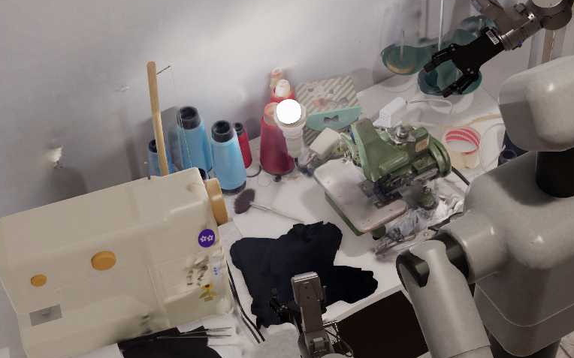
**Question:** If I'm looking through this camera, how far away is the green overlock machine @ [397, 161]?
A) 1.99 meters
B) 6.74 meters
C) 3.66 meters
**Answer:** A

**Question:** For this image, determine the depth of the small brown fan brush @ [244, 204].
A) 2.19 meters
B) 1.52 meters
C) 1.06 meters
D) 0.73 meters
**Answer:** A

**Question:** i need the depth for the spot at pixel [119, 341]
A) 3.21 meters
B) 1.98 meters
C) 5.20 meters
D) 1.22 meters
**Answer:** B

